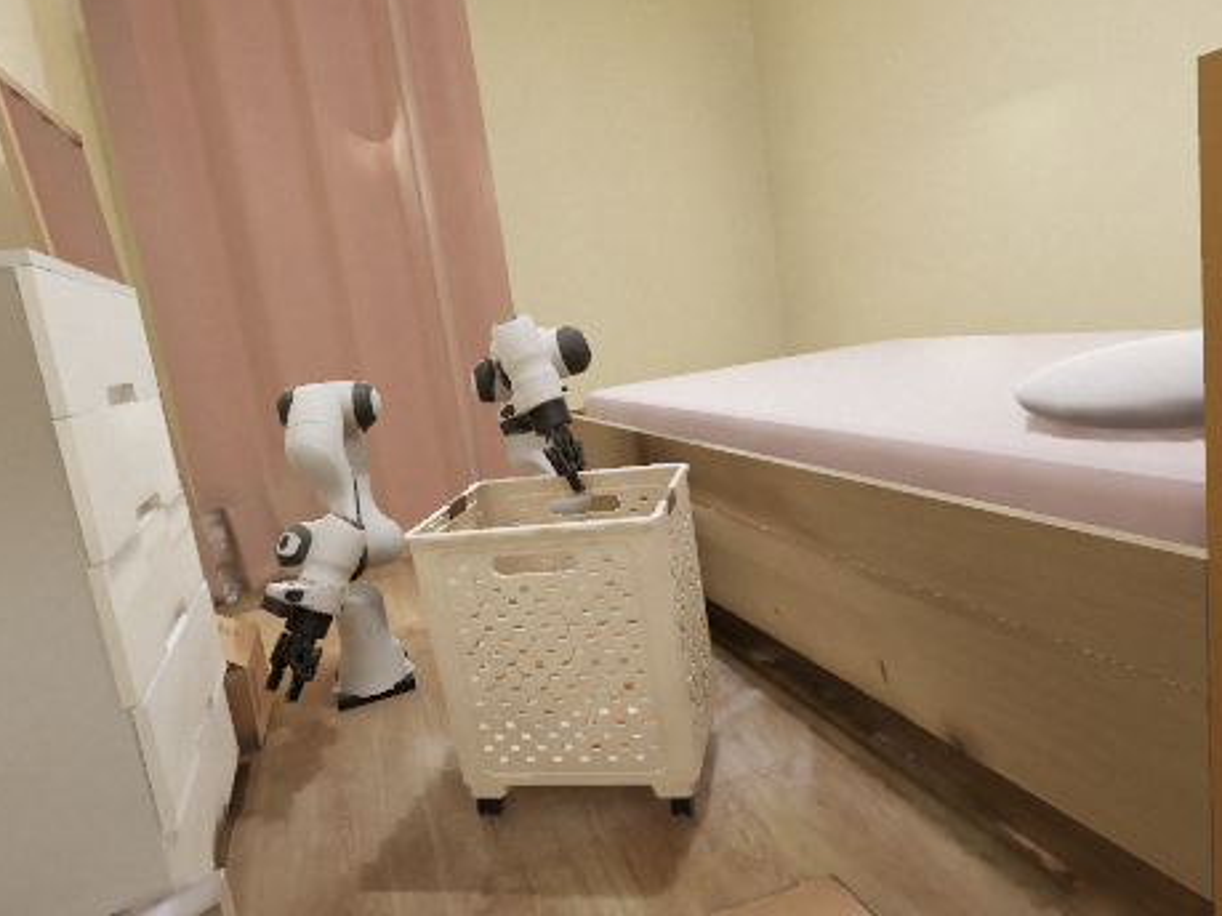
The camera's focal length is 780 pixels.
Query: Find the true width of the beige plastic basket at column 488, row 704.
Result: 0.44 metres.
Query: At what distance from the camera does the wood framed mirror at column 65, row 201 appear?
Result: 1.91 metres.
